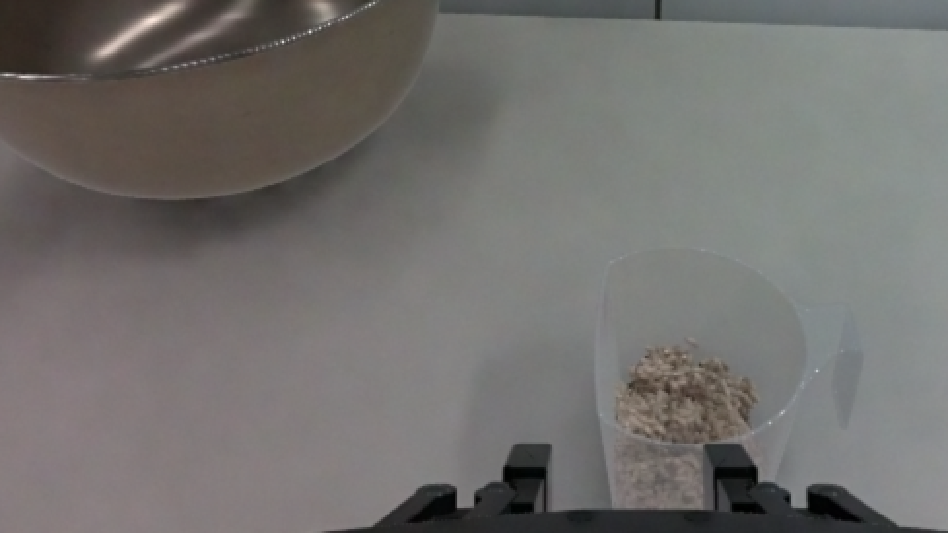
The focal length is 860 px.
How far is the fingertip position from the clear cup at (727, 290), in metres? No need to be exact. Something like 0.11 m.
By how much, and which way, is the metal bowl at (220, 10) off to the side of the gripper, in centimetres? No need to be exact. I'd say 21 cm left.
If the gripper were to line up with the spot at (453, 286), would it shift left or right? Left, judging by the image.
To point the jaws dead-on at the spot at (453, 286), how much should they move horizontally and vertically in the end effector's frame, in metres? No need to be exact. Move the gripper 0.07 m left and 0.03 m up.
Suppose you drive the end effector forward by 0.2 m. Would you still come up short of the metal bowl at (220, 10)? Yes
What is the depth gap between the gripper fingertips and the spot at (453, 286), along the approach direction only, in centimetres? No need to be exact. About 18 cm, forward only.
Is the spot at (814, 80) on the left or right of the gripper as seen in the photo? Right, as far as I can tell.
